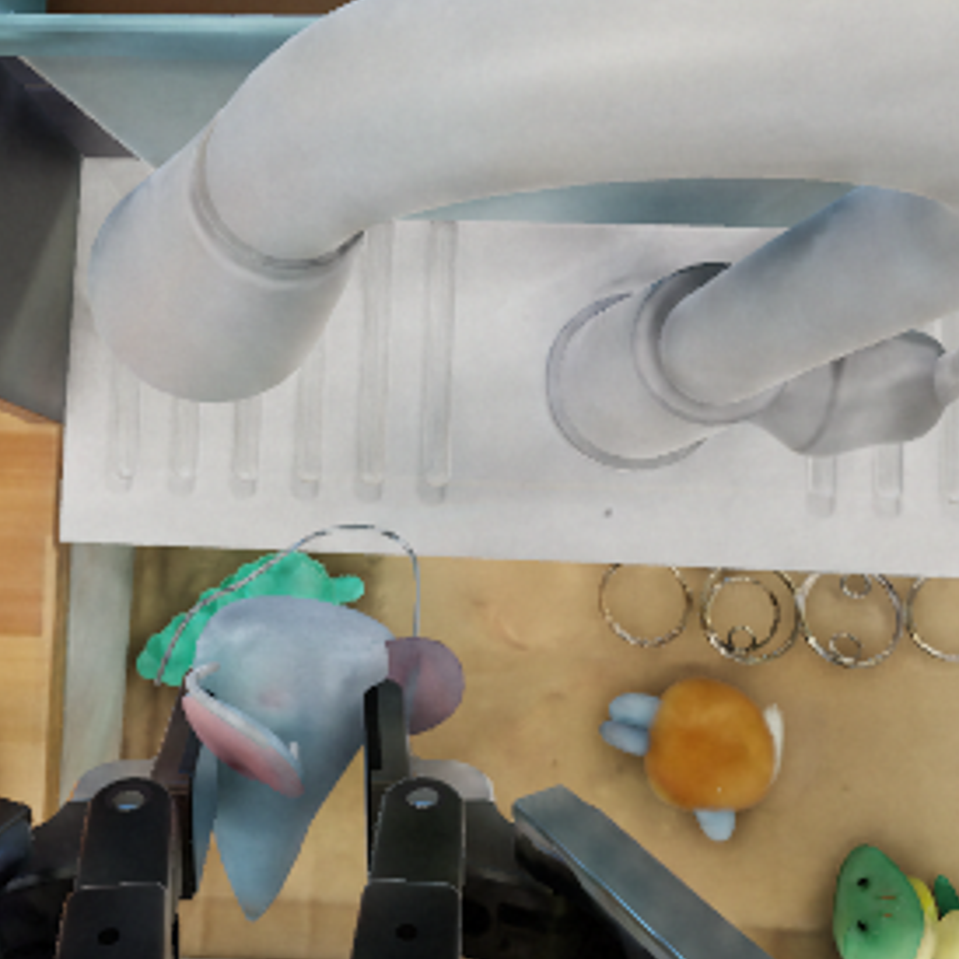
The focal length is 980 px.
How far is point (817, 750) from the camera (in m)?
0.36
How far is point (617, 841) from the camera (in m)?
0.13
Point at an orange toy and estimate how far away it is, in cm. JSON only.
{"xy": [726, 750], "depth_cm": 33.4}
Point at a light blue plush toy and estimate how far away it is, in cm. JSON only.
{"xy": [274, 722], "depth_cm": 16.6}
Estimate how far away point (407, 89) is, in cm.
7.3
